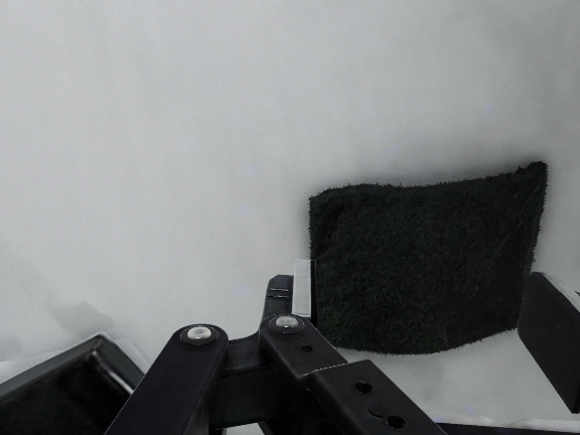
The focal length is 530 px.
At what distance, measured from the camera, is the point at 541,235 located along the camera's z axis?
0.35m

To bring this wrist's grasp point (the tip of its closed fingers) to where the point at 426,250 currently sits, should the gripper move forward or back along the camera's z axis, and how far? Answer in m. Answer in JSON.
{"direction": "forward", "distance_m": 0.153}

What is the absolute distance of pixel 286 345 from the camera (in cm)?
10.8

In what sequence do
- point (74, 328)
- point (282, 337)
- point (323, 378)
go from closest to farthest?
point (323, 378) → point (282, 337) → point (74, 328)

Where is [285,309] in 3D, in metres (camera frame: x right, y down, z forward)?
(-0.001, 0.023, 0.136)

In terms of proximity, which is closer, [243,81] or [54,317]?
[243,81]

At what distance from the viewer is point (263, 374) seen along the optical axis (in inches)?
4.40

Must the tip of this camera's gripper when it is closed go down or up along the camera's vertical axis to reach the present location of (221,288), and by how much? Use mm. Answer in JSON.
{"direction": "down", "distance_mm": 26}

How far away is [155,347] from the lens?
1.222ft

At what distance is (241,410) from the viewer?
11.3 cm

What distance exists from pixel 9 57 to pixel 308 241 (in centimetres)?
19.7

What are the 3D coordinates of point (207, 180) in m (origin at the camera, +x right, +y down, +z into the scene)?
(-0.049, -0.022, 0.316)

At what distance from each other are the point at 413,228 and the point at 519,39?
0.12 meters

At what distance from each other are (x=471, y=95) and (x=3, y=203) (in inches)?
10.99

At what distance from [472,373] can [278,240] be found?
18.8 cm

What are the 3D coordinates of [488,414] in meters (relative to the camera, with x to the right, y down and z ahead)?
(0.157, 0.155, 0.424)

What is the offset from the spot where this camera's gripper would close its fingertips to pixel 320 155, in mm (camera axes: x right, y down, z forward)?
(-20, -57, 146)

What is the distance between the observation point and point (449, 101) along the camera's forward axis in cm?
30.3

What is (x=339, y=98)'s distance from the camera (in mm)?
298

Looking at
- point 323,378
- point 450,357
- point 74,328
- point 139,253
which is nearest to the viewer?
point 323,378

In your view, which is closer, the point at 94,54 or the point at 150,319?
the point at 94,54

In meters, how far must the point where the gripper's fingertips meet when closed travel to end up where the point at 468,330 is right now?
0.21

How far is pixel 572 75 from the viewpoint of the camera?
300 mm

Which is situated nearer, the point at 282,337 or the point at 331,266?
the point at 282,337

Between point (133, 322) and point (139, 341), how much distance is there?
0.02m

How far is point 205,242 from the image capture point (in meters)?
0.34

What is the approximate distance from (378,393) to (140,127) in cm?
24.6
